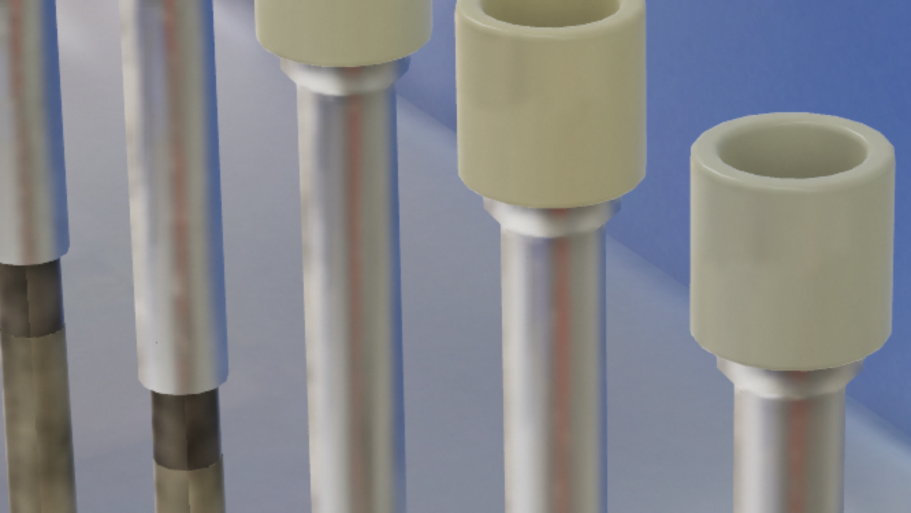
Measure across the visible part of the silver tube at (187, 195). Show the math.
Physical size ≈ 1.2 cm
Edge pixels: (130, 198), (221, 194)
Size in pixels = sqrt((221 - 130)^2 + (198 - 194)^2) = 91 px
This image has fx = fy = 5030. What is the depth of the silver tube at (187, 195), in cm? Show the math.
Depth = focal length * physical size / size in pixels = 5030 * 1.2 / 91 = 66.3 cm
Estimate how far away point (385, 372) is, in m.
0.627
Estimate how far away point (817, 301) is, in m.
0.521
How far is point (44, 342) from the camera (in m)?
0.721
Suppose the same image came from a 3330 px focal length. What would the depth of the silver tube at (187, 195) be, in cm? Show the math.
Depth = focal length * physical size / size in pixels = 3330 * 1.2 / 91 = 43.9 cm
